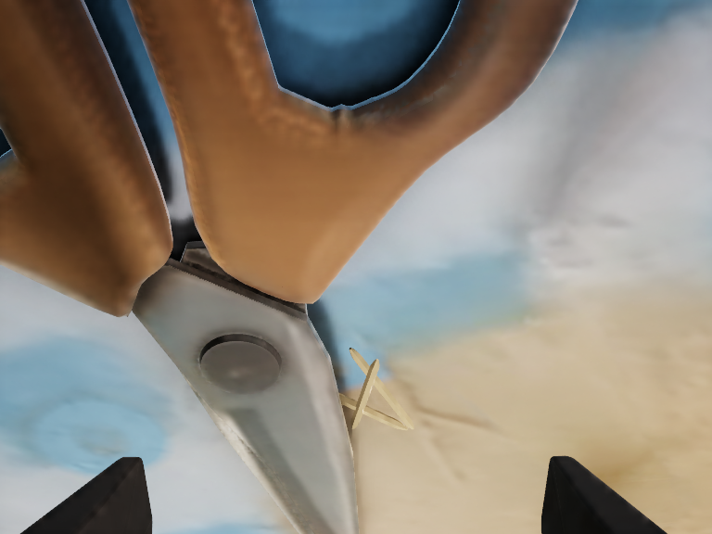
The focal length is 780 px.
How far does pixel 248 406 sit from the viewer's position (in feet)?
0.470

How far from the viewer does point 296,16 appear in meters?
0.103

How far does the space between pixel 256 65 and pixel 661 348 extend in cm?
9.5

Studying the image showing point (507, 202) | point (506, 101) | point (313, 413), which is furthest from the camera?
point (313, 413)

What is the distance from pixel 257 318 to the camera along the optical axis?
129mm

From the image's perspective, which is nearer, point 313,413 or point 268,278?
point 268,278

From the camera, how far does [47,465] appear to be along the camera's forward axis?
0.170m

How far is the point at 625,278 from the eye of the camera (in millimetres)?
134

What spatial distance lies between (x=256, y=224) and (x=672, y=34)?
0.203 feet

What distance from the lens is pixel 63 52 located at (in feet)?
0.305

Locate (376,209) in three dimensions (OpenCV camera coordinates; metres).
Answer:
(0.003, -0.008, 0.108)

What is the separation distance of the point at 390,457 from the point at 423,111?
93 mm

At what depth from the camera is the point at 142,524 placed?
11.1cm

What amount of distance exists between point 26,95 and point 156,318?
0.045 metres

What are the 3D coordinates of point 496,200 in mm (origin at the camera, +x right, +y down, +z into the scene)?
(22, -10, 123)

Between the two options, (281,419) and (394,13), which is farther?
(281,419)

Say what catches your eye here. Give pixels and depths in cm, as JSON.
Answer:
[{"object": "orange-handled scissors", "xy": [302, 158], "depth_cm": 10.2}]

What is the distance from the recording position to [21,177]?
104mm
